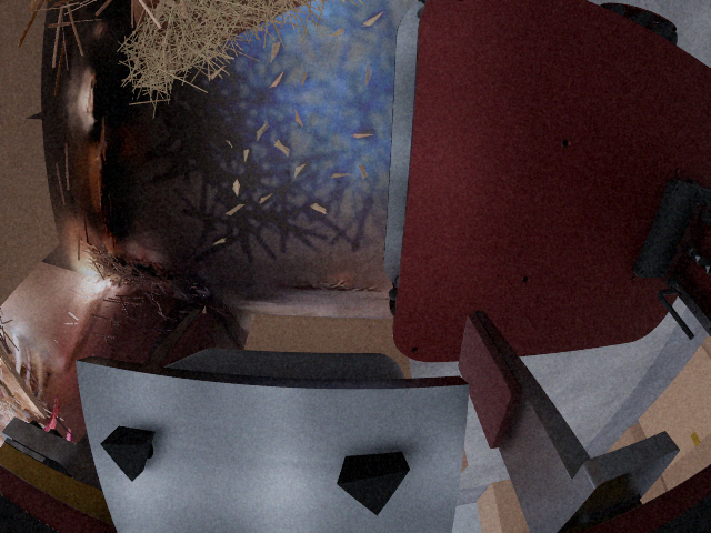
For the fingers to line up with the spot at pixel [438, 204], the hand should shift 99mm right.
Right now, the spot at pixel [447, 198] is 284mm from the gripper tips.
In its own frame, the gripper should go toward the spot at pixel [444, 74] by 93mm right and 138mm up.
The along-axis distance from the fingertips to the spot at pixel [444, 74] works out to 229mm.
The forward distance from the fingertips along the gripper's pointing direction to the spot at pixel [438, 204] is 265mm.
